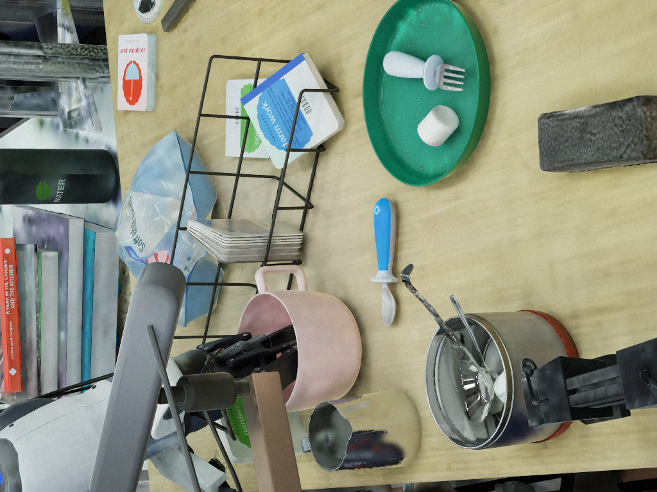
Q1. quick check: the metal jug at pixel [385, 426] or the black bottle at pixel [29, 175] closer to cam?
A1. metal jug

Q2. For this image, determine the depth of the black wire rack at pixel [279, 191]. Use feet. Leave out the unit.
A2. 5.2

Q3. How far does the camera sit from the dark grey block at pixel [627, 122]? Use feet. Leave out the unit.
A3. 3.9

Q4. Which lies at the greater depth: pixel [629, 168] or the stacked book at pixel [27, 232]?
A4. stacked book at pixel [27, 232]

Q5. Tell me how far it is between the metal jug at pixel [385, 426] and the black bottle at pixel [29, 175]. Use feet. Leave out the unit.
A5. 2.7

